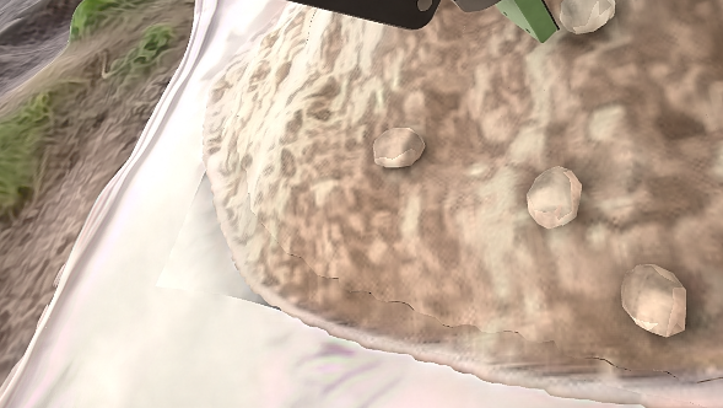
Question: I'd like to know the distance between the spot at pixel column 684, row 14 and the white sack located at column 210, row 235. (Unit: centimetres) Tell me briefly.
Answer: Roughly 22.6 cm in a straight line.

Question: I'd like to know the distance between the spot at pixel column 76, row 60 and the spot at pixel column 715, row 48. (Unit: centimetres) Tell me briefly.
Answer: Roughly 64.6 cm in a straight line.

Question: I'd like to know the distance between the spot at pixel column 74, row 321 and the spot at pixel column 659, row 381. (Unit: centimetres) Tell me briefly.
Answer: Roughly 28.8 cm in a straight line.

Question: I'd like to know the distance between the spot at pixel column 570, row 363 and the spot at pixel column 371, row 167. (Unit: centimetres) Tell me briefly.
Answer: Roughly 10.3 cm in a straight line.

